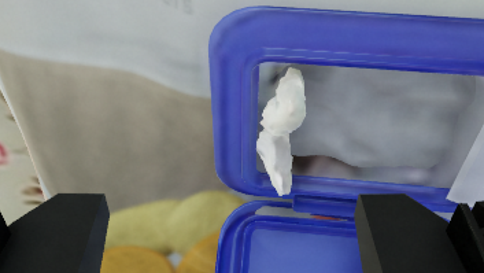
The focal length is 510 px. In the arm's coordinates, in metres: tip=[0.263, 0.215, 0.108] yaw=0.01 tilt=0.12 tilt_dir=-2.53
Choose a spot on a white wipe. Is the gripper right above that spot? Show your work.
White wipe: pixel (277, 133)
Going straight down, the gripper lands at: (240, 120)
Offset right in the picture ≈ 0.009 m
Offset up in the picture ≈ 0.006 m (as if seen from straight overhead; perspective puts the point's pixel below the landing spot)
Picture right, in the arm's axes = (cos(yaw), sin(yaw)) = (cos(0.01), sin(0.01)) = (1.000, 0.010)
Picture up, in the arm's axes = (-sin(yaw), cos(yaw)) = (-0.010, 1.000)
Move = offset right × picture right + offset up × picture up = 0.009 × (1.000, 0.010) + 0.006 × (-0.010, 1.000) = (0.009, 0.006) m
New position = tip + move = (0.263, 0.215) + (0.009, 0.006) = (0.272, 0.221) m
Length of the move = √(0.009² + 0.006²) = 0.011 m
Lined up (within 0.02 m)? 0.011 < 0.02, so yes
